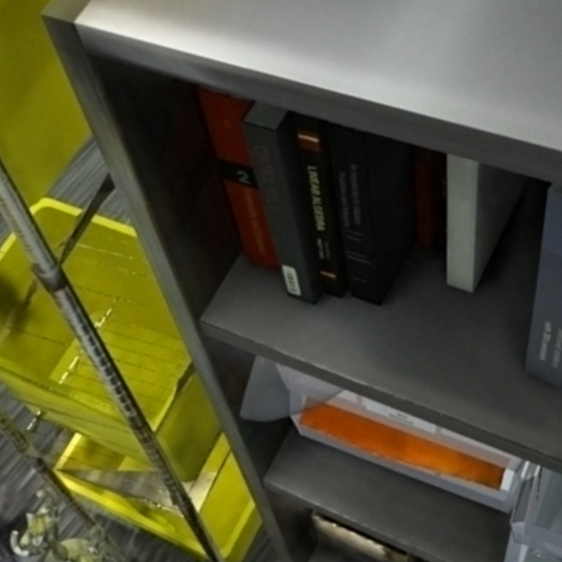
Q1. depth from camera for the spot at column 375, row 161
Use cm.
A1. 76 centimetres

Q2. What's the distance to the spot at column 519, row 263 from the camera position (cm)?
A2. 91 centimetres

Q3. How much distance separates the camera from the spot at column 361, row 249 (cm)?
A3. 84 centimetres

Q4. Distance of the spot at column 528, row 225 from the lens (cm)?
A4. 93 centimetres

Q5. I want to know how far the spot at column 519, row 263 is from the spot at column 175, row 76. Use cm.
A5. 42 centimetres

Q6. how far away is the spot at column 370, row 37 from the camera in this shot
Use cm.
A6. 58 centimetres

